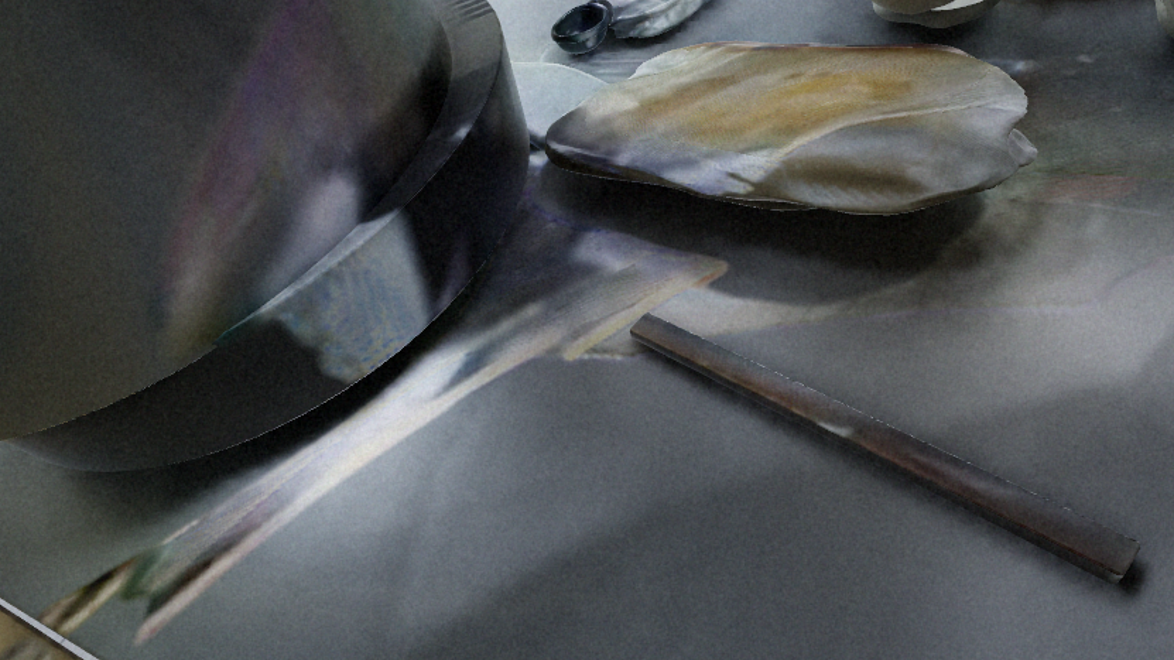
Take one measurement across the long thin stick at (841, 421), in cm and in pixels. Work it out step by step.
Actual size: about 21.5 cm
Edges: (638, 319), (1129, 565)
Apparent size = sqrt((1129 - 638)^2 + (565 - 319)^2) = 549 px
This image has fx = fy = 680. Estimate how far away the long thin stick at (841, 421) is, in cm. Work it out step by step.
Depth = focal length * actual size / apparent size = 680 * 21.5 / 549 = 26.6 cm
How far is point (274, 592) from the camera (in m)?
0.319
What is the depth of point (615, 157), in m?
0.387
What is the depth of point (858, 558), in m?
0.256
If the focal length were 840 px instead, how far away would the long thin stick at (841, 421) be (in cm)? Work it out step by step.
Depth = focal length * actual size / apparent size = 840 * 21.5 / 549 = 32.9 cm
